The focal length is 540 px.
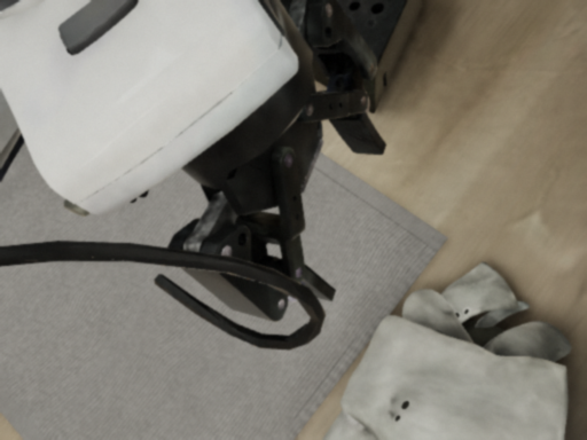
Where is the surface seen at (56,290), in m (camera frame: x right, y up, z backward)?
(-0.220, -0.066, -0.499)

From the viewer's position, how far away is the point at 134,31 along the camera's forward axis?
0.118 m

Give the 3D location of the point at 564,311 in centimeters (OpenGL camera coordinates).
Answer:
(21.0, -7.1, -41.6)

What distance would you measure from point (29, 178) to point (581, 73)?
535 mm

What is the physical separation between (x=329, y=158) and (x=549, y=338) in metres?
0.233

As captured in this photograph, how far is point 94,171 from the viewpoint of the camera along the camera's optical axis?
118 mm

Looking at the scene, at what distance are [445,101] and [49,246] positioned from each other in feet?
1.413

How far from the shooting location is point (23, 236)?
525 mm

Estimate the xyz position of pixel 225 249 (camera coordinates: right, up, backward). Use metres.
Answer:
(-0.027, -0.011, -0.210)

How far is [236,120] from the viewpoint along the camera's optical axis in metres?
0.122

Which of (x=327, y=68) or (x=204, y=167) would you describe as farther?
(x=327, y=68)

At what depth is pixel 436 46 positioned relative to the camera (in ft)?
1.671

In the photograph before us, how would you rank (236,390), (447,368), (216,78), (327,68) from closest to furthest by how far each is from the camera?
(216,78)
(327,68)
(447,368)
(236,390)

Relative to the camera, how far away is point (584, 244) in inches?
16.87

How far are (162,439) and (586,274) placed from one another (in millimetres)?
365

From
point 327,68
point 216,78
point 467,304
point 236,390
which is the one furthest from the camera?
point 236,390

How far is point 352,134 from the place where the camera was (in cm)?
30.8

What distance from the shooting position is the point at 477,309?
1.342 feet

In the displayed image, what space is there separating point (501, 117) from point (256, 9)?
0.415 metres

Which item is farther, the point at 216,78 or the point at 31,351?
the point at 31,351

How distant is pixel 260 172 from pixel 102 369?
32.2 cm

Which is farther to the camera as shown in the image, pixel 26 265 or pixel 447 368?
pixel 26 265

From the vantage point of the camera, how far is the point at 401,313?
1.438 feet
